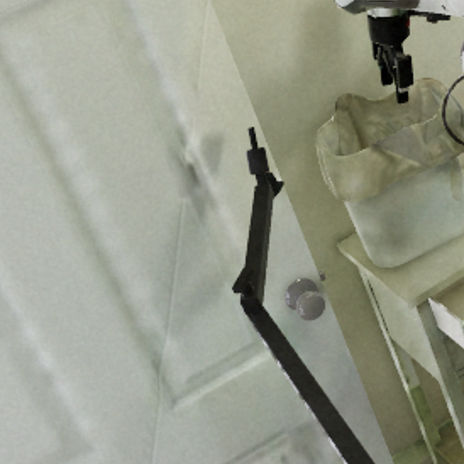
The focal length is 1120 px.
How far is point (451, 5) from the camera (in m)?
1.613
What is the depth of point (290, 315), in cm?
199.6
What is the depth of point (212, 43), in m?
1.770
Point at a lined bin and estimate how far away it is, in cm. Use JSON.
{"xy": [422, 182], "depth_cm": 216.1}
